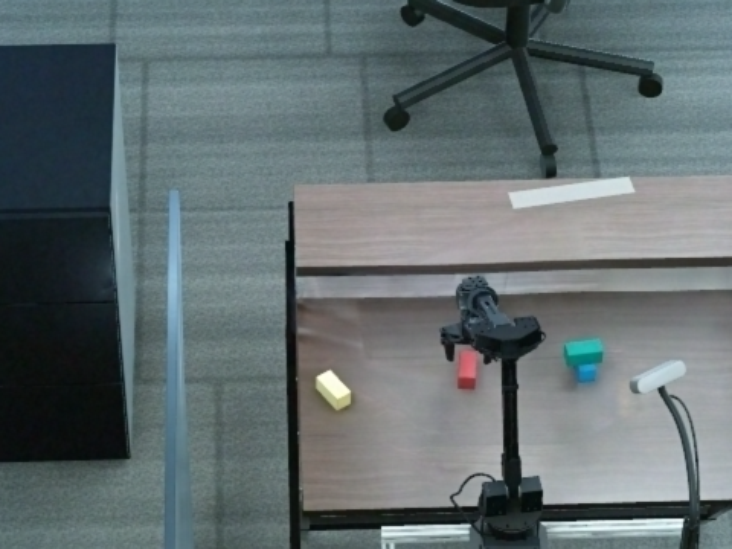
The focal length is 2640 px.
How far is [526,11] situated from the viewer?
585.3cm

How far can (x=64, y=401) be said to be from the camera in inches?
199.95

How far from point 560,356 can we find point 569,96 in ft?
5.378

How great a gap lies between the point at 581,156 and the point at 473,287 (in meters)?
1.704

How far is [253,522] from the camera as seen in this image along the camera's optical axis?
5.124 m

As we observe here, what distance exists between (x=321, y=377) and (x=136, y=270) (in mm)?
1297

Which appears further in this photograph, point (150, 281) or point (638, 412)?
point (150, 281)

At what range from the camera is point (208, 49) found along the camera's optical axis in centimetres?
610.2

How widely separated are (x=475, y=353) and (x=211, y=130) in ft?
5.387

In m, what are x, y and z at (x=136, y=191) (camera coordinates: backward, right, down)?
(-5.769, -0.501, -0.182)

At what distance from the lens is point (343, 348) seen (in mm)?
4467

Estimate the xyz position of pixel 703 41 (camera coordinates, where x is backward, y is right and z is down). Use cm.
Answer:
(-614.1, 78.6, -54.1)

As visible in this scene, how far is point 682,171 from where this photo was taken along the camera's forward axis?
19.134 ft

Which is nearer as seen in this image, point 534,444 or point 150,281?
point 534,444

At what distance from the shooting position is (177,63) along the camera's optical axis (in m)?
6.068

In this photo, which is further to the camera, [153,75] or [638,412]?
[153,75]

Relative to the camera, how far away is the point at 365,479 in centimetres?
426.5

